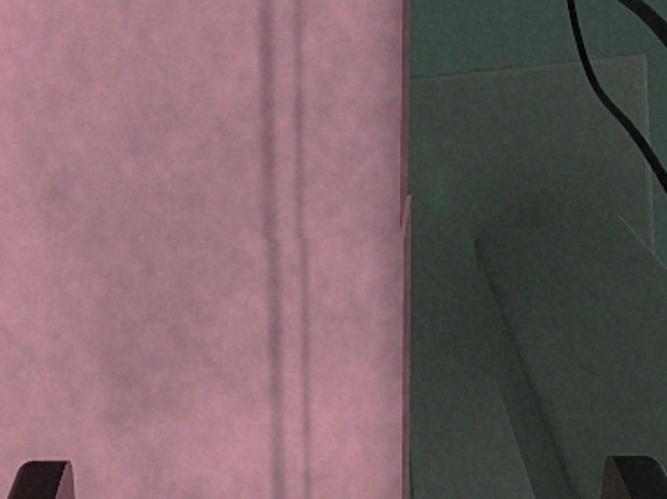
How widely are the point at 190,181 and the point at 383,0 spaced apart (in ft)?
0.12

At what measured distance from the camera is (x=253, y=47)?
0.530 feet

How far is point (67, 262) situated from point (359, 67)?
1.89 inches

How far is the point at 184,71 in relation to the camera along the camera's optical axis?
0.531ft

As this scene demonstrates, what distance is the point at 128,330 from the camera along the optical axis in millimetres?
172

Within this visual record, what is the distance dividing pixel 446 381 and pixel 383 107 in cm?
93.0

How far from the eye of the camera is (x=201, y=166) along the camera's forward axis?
16.6cm

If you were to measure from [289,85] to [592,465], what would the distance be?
1.624ft

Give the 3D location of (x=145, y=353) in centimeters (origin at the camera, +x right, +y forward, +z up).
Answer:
(-2.6, 17.3, -1.5)

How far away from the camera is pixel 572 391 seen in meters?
0.71

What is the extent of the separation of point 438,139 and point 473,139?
0.093 feet

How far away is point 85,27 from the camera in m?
0.16

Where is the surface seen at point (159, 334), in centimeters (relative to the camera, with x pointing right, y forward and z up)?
(-2.4, 17.2, -1.2)

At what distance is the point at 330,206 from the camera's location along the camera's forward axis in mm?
168

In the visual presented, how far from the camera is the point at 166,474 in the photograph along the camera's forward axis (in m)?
0.18

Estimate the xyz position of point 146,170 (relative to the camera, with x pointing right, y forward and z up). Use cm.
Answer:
(-2.5, 16.6, 1.1)

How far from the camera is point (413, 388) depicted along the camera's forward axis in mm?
1081
